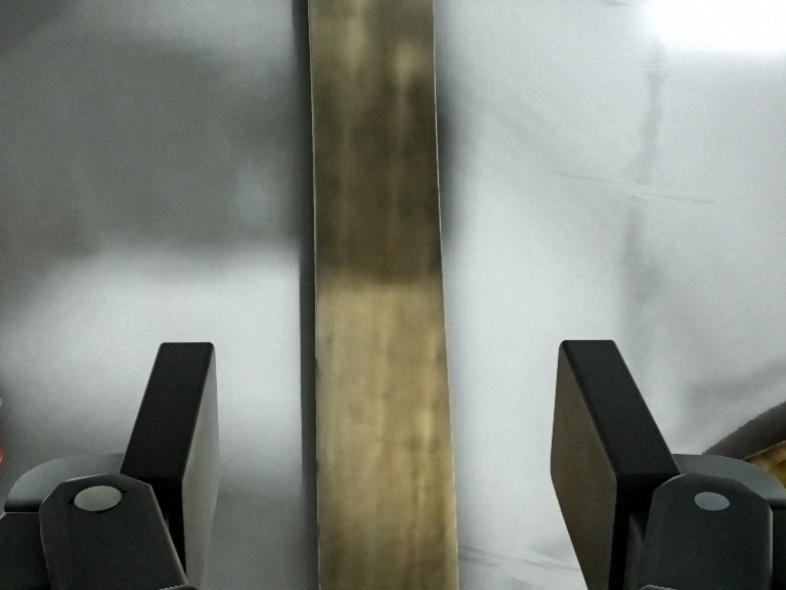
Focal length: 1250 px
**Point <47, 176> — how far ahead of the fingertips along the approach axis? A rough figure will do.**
6 centimeters

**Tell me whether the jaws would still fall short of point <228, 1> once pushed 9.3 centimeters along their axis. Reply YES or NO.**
NO

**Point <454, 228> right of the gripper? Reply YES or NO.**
YES

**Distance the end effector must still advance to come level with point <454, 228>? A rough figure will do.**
6 centimeters

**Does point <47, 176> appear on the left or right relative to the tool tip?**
left

